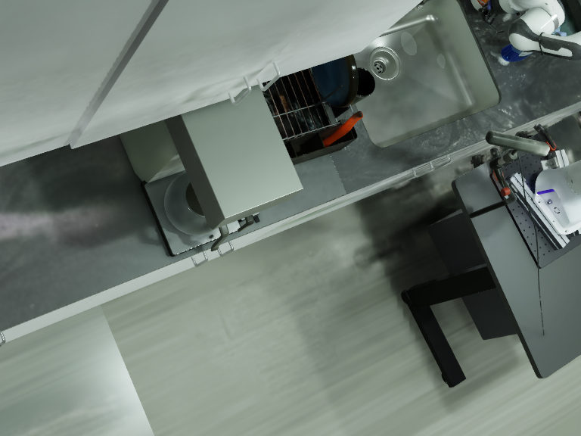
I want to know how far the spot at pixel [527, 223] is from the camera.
3.19 meters
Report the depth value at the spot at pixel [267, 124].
2.27 meters
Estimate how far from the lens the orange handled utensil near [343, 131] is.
2.70 meters
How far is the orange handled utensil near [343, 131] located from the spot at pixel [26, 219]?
0.89 meters
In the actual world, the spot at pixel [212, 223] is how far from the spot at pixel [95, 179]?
0.46 meters
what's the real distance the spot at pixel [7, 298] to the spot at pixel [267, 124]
0.78 meters
